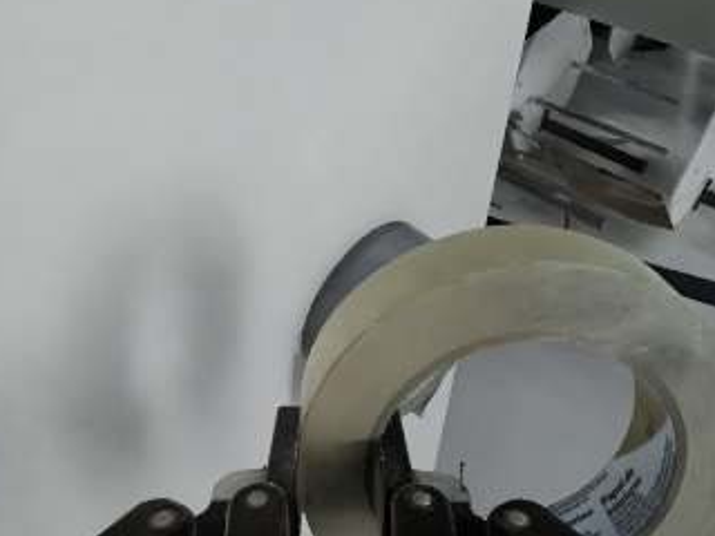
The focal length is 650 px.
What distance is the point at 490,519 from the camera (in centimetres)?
13.8

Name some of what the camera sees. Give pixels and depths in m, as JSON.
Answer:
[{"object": "beige tape roll", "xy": [684, 400], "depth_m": 0.168}]

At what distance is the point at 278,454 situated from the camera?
0.523 feet

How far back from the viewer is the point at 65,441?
0.258 metres

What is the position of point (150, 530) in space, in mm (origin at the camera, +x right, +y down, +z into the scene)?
(-40, 49, 130)

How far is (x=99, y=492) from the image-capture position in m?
0.292

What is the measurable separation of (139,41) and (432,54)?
0.527ft

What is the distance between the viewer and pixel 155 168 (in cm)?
21.7

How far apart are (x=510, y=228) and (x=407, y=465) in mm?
63

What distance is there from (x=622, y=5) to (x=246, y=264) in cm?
92.9

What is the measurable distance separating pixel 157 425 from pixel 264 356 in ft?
0.204

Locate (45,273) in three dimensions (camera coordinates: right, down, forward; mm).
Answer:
(-101, 1, 207)

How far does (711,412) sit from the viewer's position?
0.169 meters

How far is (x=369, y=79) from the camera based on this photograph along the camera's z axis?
279mm

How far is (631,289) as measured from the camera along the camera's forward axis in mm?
154
